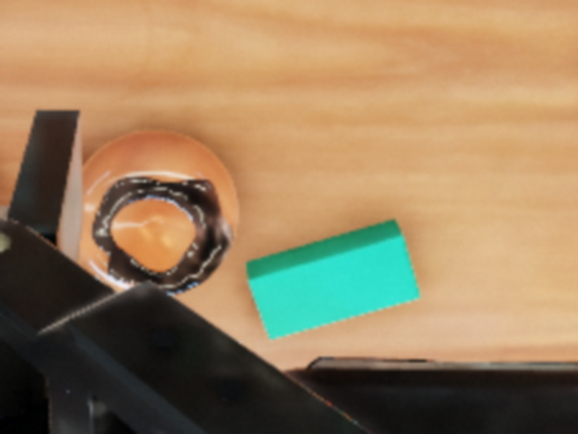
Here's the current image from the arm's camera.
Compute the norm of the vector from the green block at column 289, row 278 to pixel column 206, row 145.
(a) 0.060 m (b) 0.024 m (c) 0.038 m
a
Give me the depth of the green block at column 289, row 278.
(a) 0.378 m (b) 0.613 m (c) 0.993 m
a
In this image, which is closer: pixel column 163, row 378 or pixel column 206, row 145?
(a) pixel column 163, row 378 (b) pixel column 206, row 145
a
